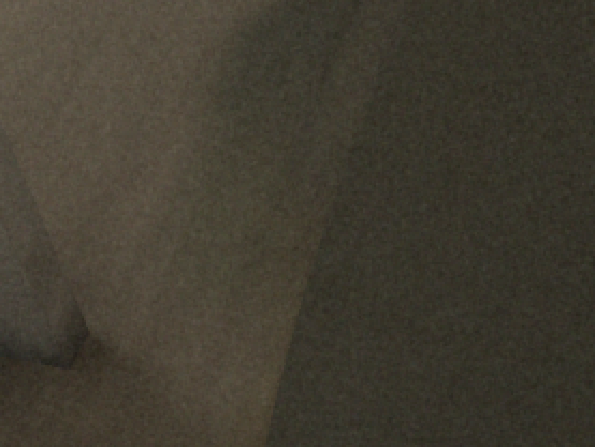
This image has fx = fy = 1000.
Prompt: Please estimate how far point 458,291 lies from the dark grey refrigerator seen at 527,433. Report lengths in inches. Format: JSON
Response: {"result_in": 2.0}

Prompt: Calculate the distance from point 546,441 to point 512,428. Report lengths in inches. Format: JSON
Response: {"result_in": 0.4}

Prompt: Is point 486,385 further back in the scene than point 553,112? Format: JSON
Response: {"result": false}

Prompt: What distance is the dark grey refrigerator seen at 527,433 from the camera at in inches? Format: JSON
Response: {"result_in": 10.3}

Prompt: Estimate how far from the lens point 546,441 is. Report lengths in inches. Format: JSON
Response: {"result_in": 10.2}

